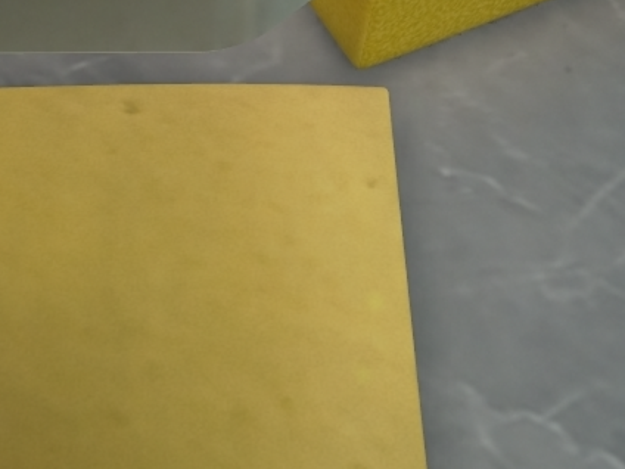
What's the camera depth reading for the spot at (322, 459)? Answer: 0.11 metres
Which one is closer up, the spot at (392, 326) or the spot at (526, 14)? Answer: The spot at (392, 326)
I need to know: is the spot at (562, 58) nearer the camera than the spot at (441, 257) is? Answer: No
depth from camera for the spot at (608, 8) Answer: 0.18 metres
